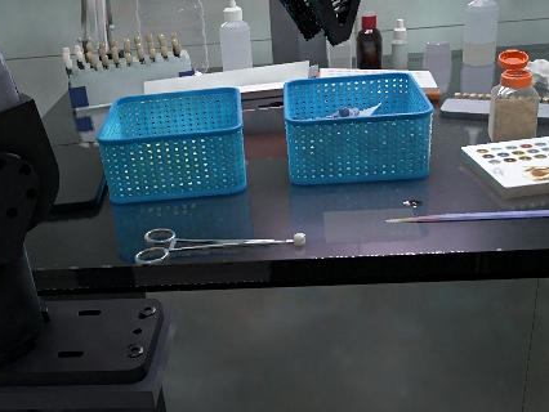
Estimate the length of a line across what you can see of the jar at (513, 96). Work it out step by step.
Actual span ≈ 4.3 cm
Opposite edges: (491, 95), (539, 99)
Apparent span = √((539 - 491)² + (99 - 95)²) = 48 px
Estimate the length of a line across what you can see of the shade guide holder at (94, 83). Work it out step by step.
Actual span ≈ 16.0 cm
Opposite edges: (68, 81), (190, 61)
Apparent span = √((190 - 68)² + (81 - 61)²) = 124 px
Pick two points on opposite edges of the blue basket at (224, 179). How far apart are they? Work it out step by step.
Actual span ≈ 12.5 cm
Opposite edges: (100, 151), (243, 138)
Apparent span = √((243 - 100)² + (151 - 138)²) = 144 px
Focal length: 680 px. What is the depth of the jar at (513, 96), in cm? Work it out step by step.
Depth = focal length × actual span / apparent span = 680 × 4.3 / 48 = 60.9 cm
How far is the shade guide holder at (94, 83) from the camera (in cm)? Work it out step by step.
Depth = focal length × actual span / apparent span = 680 × 16.0 / 124 = 87.7 cm
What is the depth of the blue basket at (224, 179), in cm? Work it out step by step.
Depth = focal length × actual span / apparent span = 680 × 12.5 / 144 = 59.0 cm
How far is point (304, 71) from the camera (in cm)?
85.7
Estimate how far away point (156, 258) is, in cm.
51.8
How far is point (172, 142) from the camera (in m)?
0.585
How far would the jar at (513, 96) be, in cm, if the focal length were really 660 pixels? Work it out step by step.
Depth = focal length × actual span / apparent span = 660 × 4.3 / 48 = 59.1 cm
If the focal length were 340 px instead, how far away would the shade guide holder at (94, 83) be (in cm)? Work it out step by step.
Depth = focal length × actual span / apparent span = 340 × 16.0 / 124 = 43.9 cm
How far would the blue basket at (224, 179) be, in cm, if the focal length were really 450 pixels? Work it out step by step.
Depth = focal length × actual span / apparent span = 450 × 12.5 / 144 = 39.1 cm
